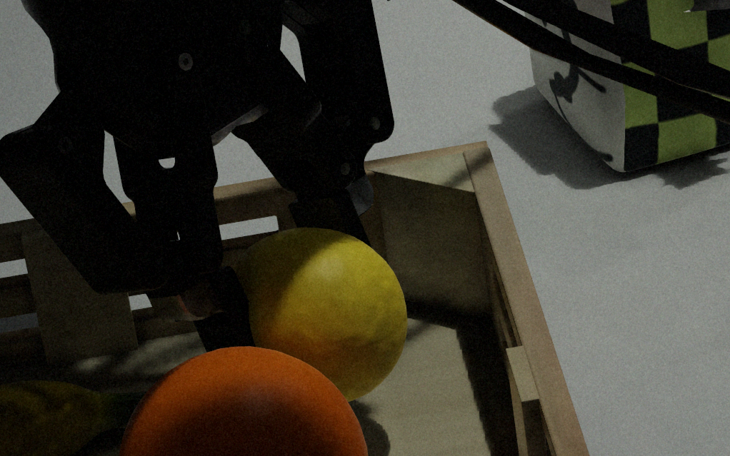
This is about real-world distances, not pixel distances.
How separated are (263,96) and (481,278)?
0.12 m

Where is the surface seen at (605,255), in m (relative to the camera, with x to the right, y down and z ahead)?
(0.081, 0.009, 1.144)

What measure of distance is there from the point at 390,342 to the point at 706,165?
214 millimetres

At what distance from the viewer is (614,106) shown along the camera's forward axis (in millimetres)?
1174

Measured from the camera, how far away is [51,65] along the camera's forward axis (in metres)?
1.33

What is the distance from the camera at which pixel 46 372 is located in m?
1.11

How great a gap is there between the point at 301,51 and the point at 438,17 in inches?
10.52

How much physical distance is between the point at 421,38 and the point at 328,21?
0.27m

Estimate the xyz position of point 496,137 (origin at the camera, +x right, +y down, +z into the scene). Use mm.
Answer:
(47, -33, 1229)

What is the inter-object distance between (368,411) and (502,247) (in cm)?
6.9

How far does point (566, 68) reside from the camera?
1.19 meters

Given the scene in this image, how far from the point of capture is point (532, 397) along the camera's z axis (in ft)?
3.18

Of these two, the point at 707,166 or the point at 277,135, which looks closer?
the point at 277,135

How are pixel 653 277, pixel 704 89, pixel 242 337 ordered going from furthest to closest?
1. pixel 653 277
2. pixel 242 337
3. pixel 704 89

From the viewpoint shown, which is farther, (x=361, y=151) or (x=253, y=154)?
(x=253, y=154)

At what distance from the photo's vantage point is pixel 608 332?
1099 mm

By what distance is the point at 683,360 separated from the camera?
42.47 inches

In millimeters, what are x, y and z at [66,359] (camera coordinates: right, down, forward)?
(-98, 43, 1117)

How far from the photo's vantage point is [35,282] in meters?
1.10

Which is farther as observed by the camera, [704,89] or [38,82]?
[38,82]

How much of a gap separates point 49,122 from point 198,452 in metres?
0.11

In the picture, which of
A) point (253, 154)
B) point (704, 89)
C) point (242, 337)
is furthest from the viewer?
point (253, 154)

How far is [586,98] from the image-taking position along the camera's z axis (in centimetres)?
118.6
